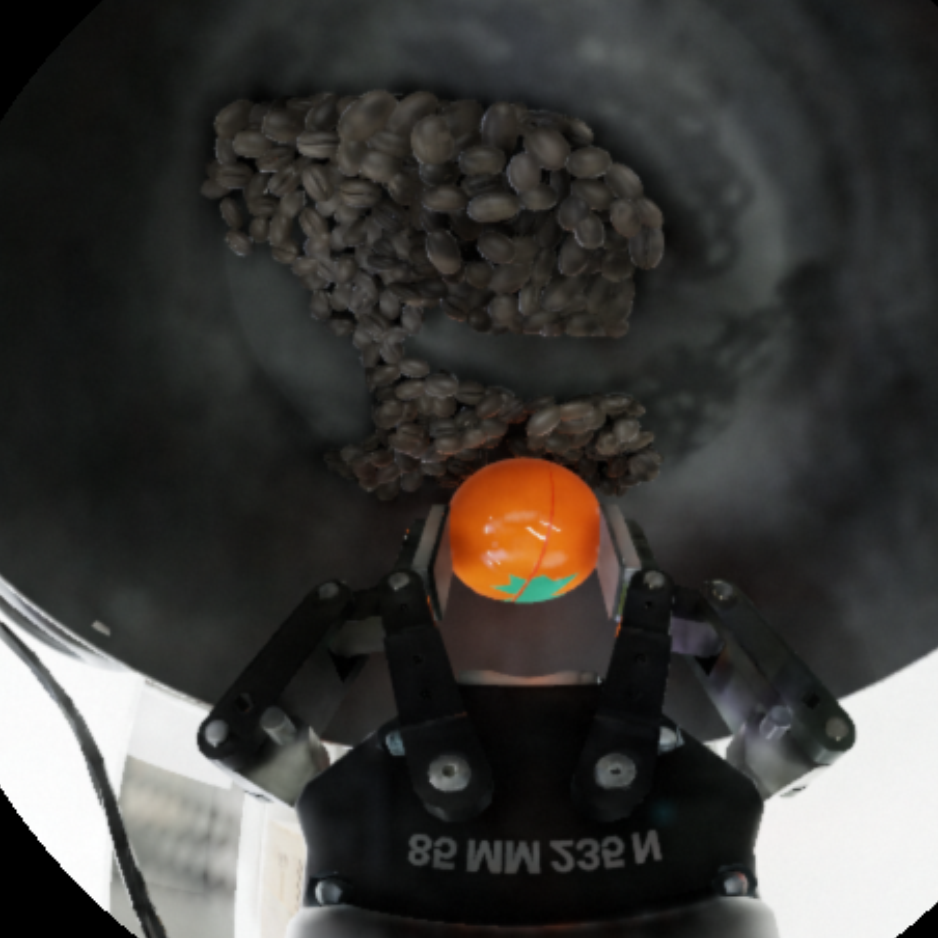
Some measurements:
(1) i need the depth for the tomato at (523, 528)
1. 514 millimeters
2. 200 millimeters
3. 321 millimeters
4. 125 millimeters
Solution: 4. 125 millimeters
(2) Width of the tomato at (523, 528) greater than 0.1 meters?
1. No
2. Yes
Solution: 1. No
